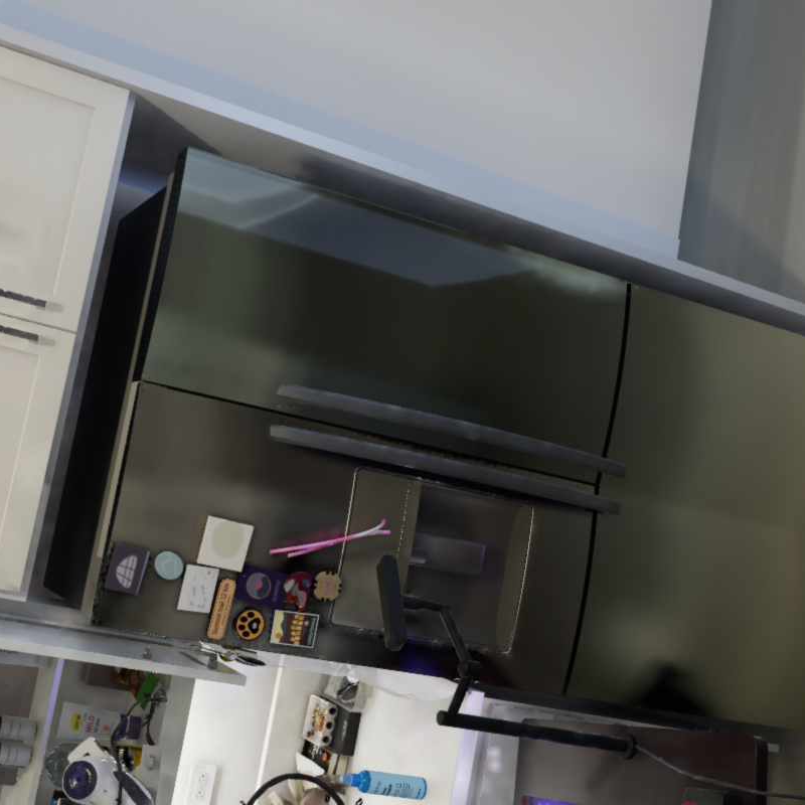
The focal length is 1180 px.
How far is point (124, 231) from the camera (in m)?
2.783
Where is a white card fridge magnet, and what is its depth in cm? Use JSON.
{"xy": [217, 549], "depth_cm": 216.6}
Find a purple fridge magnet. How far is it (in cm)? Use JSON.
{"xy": [129, 565], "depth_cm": 211.1}
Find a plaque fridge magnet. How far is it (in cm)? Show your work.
Position in the image: (222, 613)
Opposite edges: (213, 638), (228, 578)
Span in the image = √((228 - 213)² + (638 - 578)²) = 62 px
True span ≈ 11.4 cm
Distance from the camera = focal length · true span / span in the image = 1180 · 11.4 / 62 = 217.0 cm
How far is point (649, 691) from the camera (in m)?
2.546
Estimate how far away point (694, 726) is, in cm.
298.2
